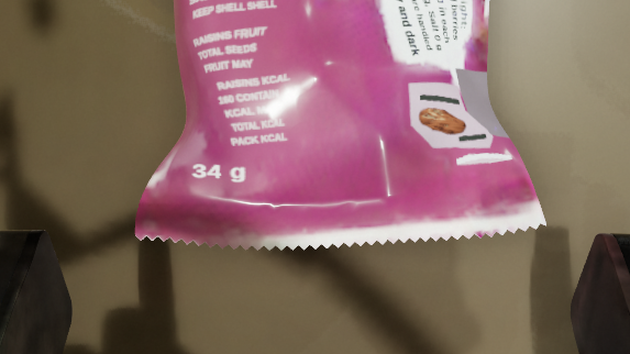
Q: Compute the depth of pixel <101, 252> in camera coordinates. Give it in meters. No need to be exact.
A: 0.19 m
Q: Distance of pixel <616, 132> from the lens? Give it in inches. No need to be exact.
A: 6 in
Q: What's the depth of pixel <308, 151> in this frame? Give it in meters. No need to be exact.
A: 0.13 m
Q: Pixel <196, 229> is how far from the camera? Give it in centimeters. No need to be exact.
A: 13 cm
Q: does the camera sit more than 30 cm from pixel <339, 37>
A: no
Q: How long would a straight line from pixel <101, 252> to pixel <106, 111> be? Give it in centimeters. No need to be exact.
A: 4 cm
